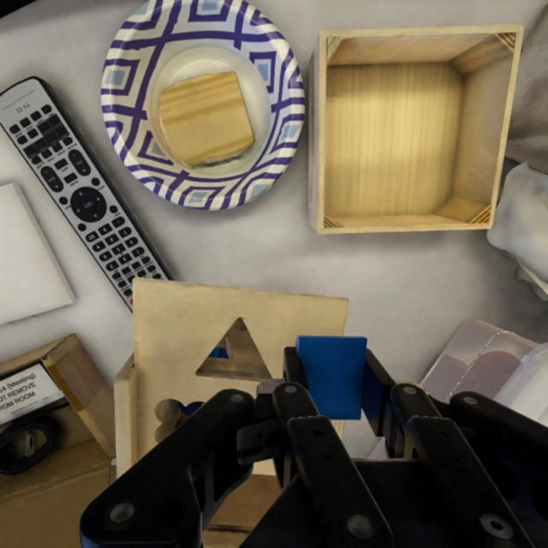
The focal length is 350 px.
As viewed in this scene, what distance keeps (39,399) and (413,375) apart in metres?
0.374

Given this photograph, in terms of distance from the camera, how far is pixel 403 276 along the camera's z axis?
334 mm

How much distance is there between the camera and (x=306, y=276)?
0.333 meters

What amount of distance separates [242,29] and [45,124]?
0.553 feet

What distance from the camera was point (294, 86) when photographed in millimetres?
252

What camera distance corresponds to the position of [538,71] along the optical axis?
0.252 meters

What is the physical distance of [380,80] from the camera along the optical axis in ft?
0.927

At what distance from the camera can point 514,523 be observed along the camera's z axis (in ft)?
0.215

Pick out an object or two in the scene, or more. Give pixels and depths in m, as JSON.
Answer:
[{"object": "small wooden box", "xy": [381, 130], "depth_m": 0.293}, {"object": "silver black remote", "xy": [85, 210], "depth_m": 0.290}, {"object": "black power adapter cable", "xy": [24, 464], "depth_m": 0.369}, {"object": "flat wooden block", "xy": [206, 108], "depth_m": 0.281}]

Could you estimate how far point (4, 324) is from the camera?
13.51 inches

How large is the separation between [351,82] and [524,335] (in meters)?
0.300

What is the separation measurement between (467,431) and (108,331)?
329 mm

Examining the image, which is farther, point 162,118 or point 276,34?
point 162,118

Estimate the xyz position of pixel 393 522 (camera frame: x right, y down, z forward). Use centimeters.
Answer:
(2.5, 5.1, 7.1)

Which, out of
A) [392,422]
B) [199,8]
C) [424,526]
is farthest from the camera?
[199,8]

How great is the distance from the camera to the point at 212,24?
0.836ft

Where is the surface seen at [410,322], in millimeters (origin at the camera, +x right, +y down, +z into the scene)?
(138, 49, 348)

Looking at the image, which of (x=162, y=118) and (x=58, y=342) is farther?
(x=58, y=342)
